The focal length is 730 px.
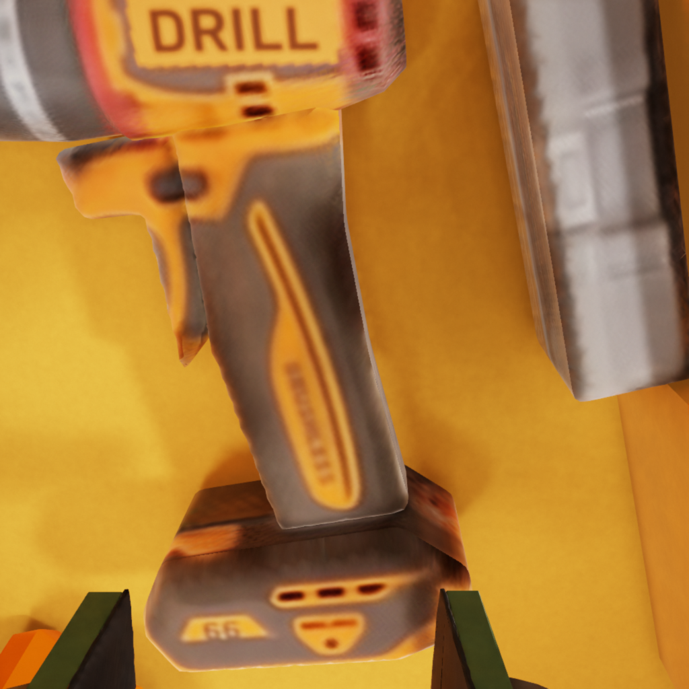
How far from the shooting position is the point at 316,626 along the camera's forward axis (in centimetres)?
21.3

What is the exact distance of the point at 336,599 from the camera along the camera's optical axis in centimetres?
21.1

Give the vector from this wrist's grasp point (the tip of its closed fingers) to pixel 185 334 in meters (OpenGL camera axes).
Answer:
(-0.032, 0.066, -0.039)

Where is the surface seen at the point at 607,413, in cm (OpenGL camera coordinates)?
(9.3, -2.4, -25.9)

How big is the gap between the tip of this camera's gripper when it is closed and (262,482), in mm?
60

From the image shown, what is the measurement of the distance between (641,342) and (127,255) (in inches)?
6.40

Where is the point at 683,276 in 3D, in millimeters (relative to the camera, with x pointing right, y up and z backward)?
(84, 17, -182)

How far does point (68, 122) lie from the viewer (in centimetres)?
18.6

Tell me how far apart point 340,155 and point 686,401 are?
4.39 inches

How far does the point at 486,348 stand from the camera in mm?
252

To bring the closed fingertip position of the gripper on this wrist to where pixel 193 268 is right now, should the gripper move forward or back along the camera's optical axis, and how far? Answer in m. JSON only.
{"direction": "forward", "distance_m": 0.034}

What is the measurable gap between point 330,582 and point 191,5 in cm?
15.4

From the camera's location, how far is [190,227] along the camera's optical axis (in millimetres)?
199

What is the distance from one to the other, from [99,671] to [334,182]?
12.8 centimetres

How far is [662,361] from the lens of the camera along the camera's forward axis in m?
0.19

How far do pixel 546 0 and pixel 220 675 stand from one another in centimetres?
27.6

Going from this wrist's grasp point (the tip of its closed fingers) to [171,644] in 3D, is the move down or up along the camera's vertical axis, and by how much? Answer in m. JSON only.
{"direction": "down", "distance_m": 0.026}

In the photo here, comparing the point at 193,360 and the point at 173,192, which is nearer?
the point at 173,192

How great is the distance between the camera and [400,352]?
0.25 meters

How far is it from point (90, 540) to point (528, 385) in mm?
177

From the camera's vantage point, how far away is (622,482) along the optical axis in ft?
0.88

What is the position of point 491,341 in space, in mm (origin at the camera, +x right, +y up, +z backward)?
(51, 1, -251)

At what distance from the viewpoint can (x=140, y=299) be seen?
250mm

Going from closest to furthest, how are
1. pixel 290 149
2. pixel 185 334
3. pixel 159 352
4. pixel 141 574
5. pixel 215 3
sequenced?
pixel 215 3 < pixel 290 149 < pixel 185 334 < pixel 159 352 < pixel 141 574

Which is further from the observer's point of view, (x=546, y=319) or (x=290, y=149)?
(x=546, y=319)

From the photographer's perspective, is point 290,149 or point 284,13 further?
point 290,149

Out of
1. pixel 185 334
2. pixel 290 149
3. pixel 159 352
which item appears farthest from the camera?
pixel 159 352
